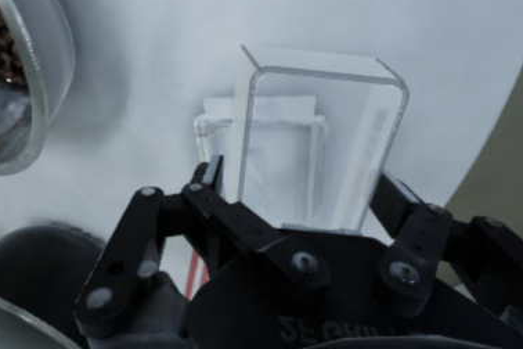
Work out how far the gripper fingertips are from the point at column 20, row 93.
Options: 90.9 centimeters | 26.2 centimeters | 48.8 centimeters | 14.1 centimeters
26.2 centimeters
